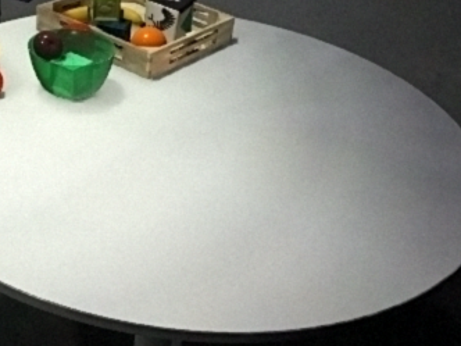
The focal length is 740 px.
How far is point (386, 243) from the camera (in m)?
1.012
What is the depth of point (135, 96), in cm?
131.4
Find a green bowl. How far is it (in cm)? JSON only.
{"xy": [92, 45], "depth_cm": 133.7}
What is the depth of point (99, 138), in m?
1.184
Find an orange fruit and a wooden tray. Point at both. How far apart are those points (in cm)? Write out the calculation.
Orange fruit: pixel (158, 38), depth ≈ 138.3 cm
Wooden tray: pixel (221, 27), depth ≈ 150.7 cm
Gap in the image plane ≈ 13.7 cm
Depth gap = 150.7 − 138.3 = 12.4 cm
Distance = √(gap in the image plane² + depth gap²) = √(13.7² + 12.4²) = 18.5 cm
